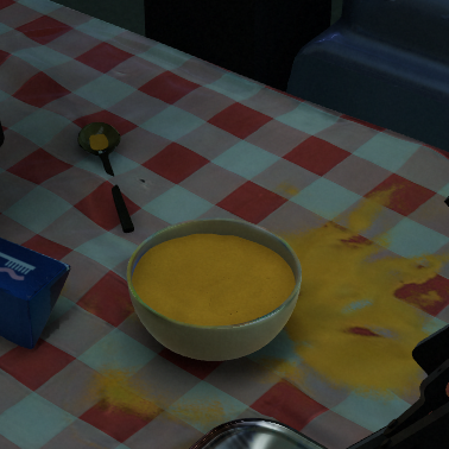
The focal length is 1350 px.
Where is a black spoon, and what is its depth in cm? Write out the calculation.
Position in the image: (90, 141)
Opposite edges: (95, 155), (118, 131)
Apparent size = sqrt((118 - 95)^2 + (155 - 131)^2) = 33 px
True size: about 2.8 cm
Depth = focal length * true size / apparent size = 1350 * 2.8 / 33 = 114.5 cm
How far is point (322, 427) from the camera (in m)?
0.84
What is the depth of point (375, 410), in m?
0.85
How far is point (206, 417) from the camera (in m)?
0.85
